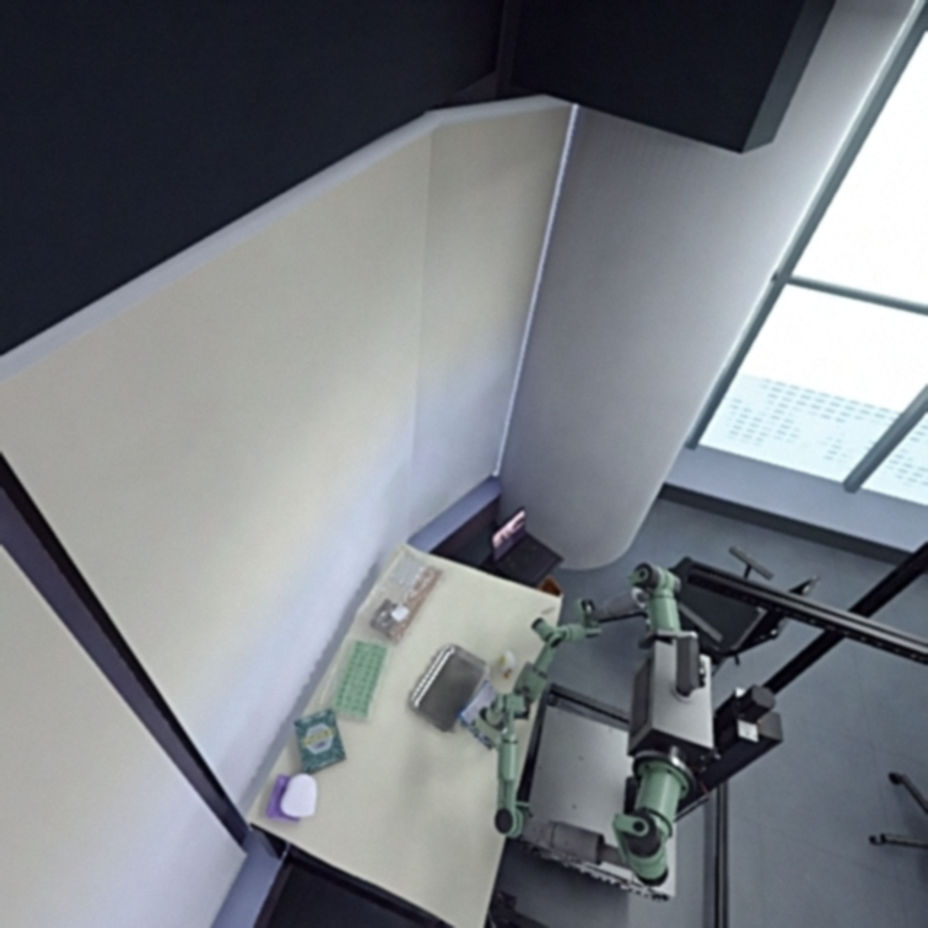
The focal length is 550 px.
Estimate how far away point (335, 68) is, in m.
1.068
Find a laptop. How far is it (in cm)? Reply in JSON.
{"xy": [522, 554], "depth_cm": 283.9}
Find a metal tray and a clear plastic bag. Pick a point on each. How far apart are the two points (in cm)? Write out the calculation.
Metal tray: pixel (450, 688), depth ≈ 207.0 cm
Clear plastic bag: pixel (406, 589), depth ≈ 230.4 cm
Offset in the image plane ≈ 37.0 cm
Depth offset = 230.4 - 207.0 = 23.4 cm
Straight-line distance = sqrt(offset in the image plane^2 + depth offset^2) = sqrt(37.0^2 + 23.4^2) = 43.8 cm
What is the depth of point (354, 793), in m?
1.789
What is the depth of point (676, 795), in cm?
143.0
